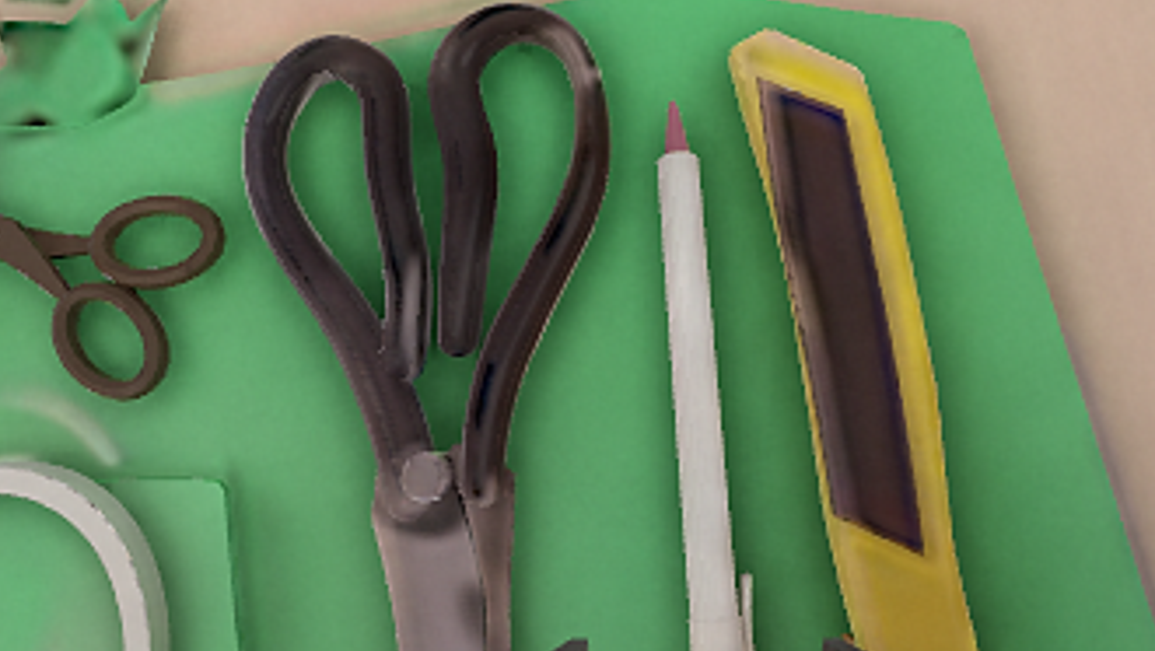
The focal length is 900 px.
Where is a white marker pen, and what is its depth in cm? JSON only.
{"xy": [673, 169], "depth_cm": 20.0}
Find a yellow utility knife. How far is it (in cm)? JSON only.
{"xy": [859, 470], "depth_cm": 17.5}
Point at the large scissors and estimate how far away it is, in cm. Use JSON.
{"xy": [449, 635], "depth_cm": 18.4}
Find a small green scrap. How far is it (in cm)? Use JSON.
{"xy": [75, 68], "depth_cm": 23.3}
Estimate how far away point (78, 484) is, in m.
0.20
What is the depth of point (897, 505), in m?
0.17
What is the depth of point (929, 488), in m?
0.17
